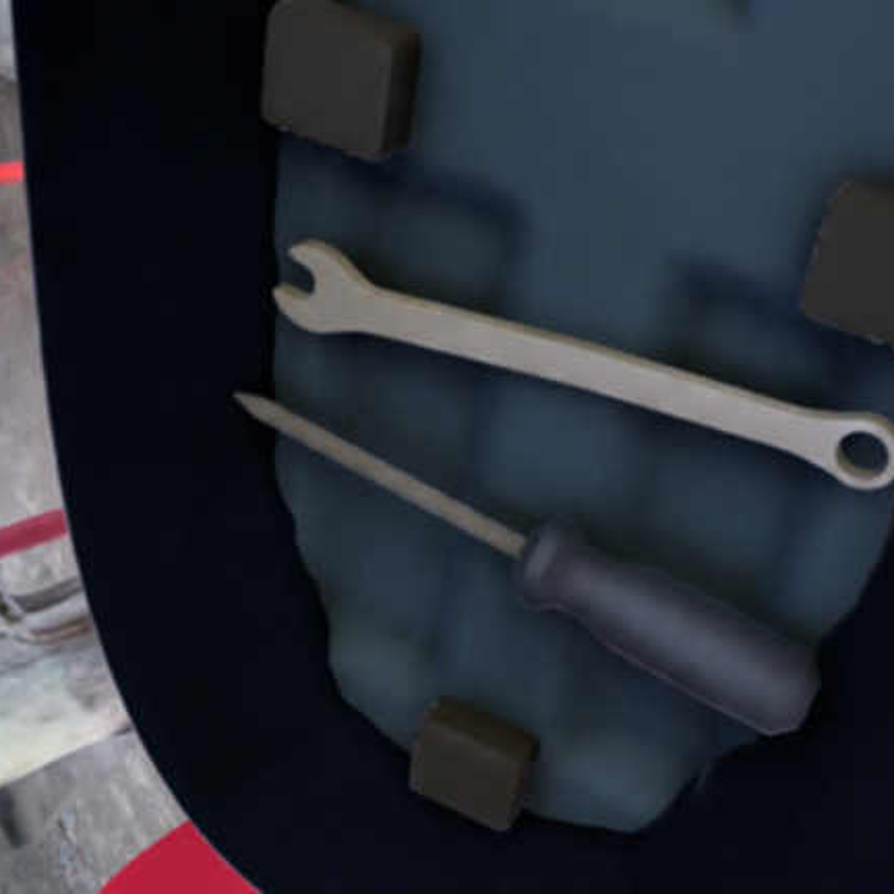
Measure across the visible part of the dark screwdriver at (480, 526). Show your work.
True size: about 15.1 cm
Opposite edges: (234, 394), (810, 704)
Size in the image = sqrt((810 - 234)^2 + (704 - 394)^2) = 654 px
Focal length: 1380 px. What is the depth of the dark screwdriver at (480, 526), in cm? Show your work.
Distance from the camera = focal length * true size / size in the image = 1380 * 15.1 / 654 = 31.9 cm
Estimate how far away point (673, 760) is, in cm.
35.0
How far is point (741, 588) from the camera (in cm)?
31.9
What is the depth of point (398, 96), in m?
0.280
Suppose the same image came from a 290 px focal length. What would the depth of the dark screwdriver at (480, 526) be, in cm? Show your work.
Distance from the camera = focal length * true size / size in the image = 290 * 15.1 / 654 = 6.7 cm
